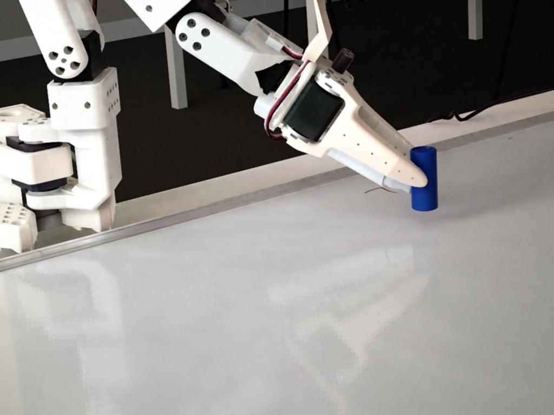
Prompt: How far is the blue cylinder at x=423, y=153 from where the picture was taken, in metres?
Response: Roughly 0.795 metres from the viewpoint.

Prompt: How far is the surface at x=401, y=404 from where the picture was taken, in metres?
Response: Roughly 0.589 metres from the viewpoint.

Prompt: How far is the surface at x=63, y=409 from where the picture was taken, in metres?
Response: Roughly 0.606 metres from the viewpoint.

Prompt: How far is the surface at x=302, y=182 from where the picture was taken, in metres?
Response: Roughly 0.910 metres from the viewpoint.

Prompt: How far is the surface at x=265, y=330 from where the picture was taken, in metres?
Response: Roughly 0.677 metres from the viewpoint.

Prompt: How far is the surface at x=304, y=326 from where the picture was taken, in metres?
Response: Roughly 0.679 metres from the viewpoint.

